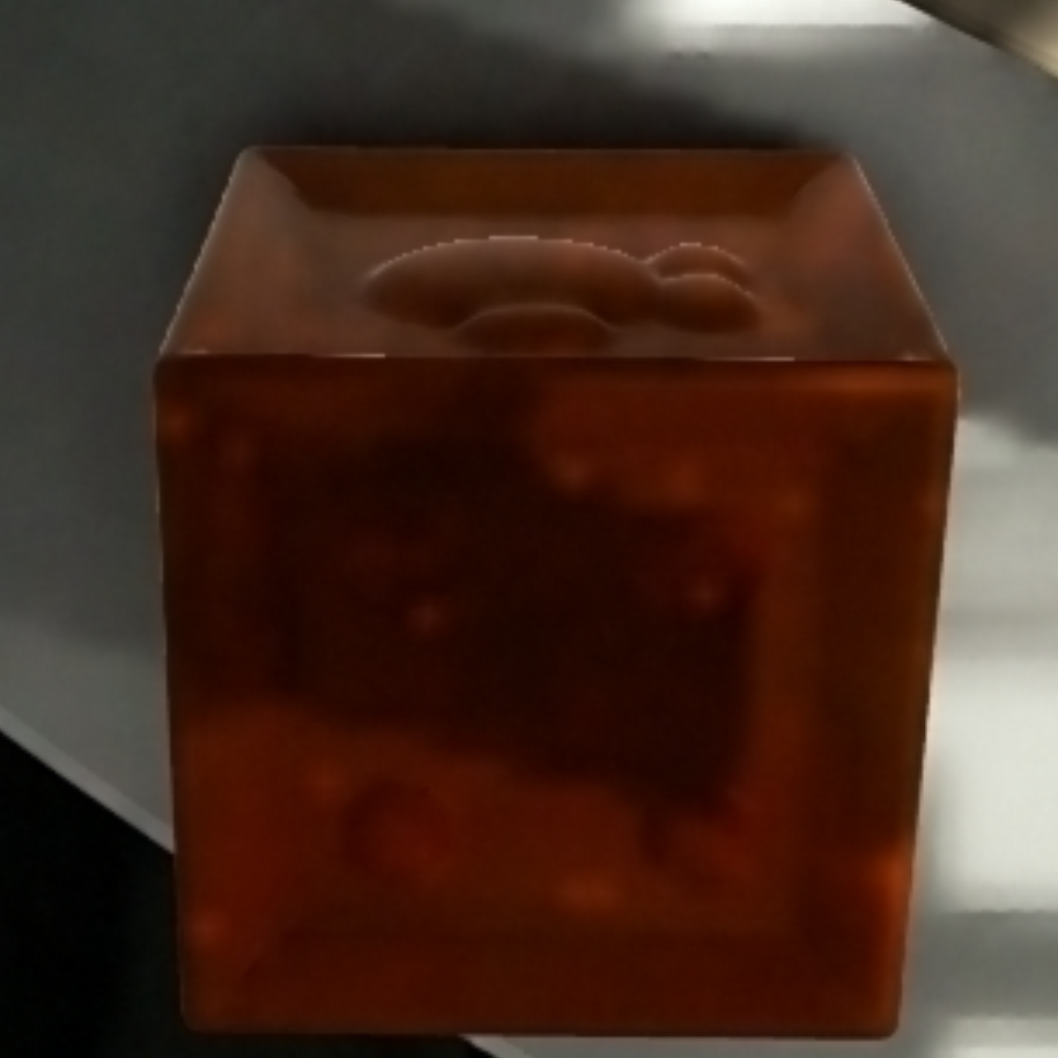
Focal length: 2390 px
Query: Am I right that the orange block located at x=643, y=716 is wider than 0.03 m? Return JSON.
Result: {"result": true}
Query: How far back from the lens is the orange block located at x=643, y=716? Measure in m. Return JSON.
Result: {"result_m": 0.17}
